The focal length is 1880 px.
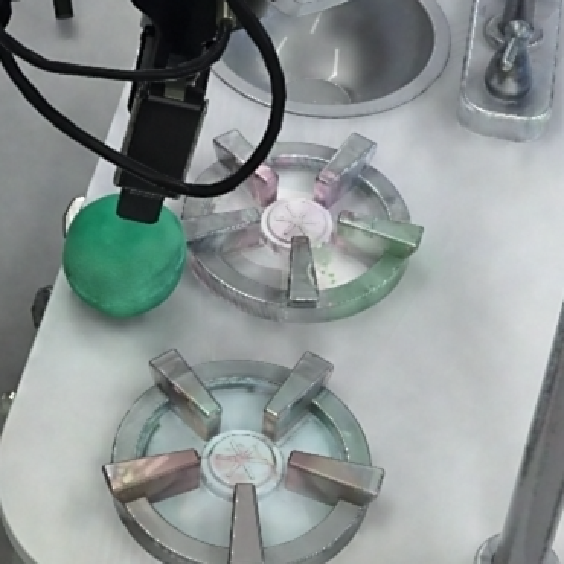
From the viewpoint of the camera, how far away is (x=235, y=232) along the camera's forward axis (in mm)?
1042

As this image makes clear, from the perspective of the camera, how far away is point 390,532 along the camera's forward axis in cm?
94.0

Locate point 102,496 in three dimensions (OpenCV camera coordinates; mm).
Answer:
(-89, 106, 943)

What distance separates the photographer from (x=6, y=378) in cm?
153.9

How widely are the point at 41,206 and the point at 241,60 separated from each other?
479mm

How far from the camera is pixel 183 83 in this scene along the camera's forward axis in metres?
0.854

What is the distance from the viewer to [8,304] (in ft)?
5.225

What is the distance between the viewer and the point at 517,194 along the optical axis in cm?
110.7

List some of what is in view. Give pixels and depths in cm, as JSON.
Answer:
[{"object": "tap knob", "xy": [512, 76], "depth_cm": 112.1}, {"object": "green ball", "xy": [134, 252], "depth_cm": 98.4}]

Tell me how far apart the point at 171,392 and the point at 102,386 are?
0.044 m

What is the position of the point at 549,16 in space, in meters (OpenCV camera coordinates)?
(0.170, -0.169, 1.191)

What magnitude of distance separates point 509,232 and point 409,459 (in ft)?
0.585

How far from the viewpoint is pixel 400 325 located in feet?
3.386

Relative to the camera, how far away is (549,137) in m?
1.142
